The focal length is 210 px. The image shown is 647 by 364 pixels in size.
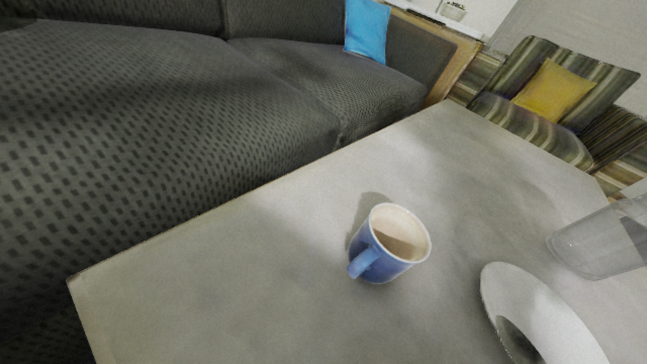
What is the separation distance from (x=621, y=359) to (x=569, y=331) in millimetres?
74

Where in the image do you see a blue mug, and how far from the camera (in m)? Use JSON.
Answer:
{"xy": [397, 234], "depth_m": 0.225}

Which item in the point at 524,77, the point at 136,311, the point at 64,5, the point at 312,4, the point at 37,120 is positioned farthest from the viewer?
the point at 524,77

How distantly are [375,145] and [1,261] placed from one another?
1.566 ft

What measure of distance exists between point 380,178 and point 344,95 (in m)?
0.338

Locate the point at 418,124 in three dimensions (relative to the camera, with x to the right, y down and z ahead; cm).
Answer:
(26.2, -15.8, 57.1)

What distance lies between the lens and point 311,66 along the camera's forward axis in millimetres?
676

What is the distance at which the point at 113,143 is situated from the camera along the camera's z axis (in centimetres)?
24.8

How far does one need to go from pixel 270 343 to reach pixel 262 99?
15.92 inches

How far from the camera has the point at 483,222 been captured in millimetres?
346

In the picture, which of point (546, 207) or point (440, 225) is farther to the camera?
point (546, 207)

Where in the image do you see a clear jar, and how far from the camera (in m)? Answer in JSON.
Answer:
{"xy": [608, 247], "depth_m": 0.285}

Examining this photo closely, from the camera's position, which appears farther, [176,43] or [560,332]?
[176,43]

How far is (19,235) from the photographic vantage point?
0.593 feet

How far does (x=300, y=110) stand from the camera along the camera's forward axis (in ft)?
1.501

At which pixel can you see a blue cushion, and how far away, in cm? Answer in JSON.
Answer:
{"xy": [360, 25], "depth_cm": 95.9}

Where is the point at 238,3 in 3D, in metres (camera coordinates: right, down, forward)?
(-0.266, -0.556, 0.642)

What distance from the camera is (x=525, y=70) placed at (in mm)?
1271

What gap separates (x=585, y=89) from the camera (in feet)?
3.666

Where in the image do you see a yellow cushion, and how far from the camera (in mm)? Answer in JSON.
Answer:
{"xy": [566, 87], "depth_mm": 1128}

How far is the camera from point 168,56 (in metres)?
0.427
